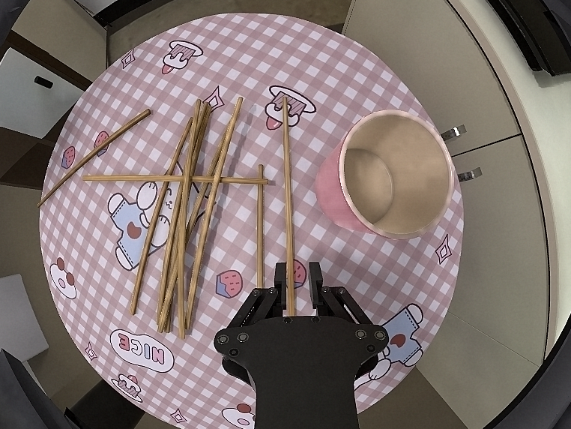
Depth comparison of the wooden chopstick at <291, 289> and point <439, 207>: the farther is the wooden chopstick at <291, 289>.
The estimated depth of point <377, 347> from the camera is 0.108 m.
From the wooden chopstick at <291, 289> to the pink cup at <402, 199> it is 0.140 m.
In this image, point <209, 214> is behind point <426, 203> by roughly 0.062 m.
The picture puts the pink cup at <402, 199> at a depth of 0.222 m.
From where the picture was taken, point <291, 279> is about 0.248 m away.
